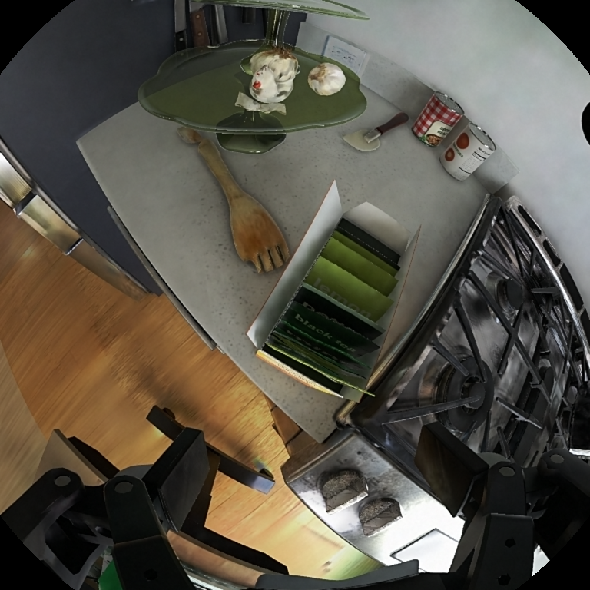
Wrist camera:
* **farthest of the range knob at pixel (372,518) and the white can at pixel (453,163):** the white can
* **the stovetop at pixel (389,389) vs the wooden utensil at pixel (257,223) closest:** the stovetop
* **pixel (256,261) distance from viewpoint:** 29cm
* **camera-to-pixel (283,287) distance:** 16cm
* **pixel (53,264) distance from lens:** 104cm
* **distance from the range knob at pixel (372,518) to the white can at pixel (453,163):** 61cm
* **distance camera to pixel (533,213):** 39cm
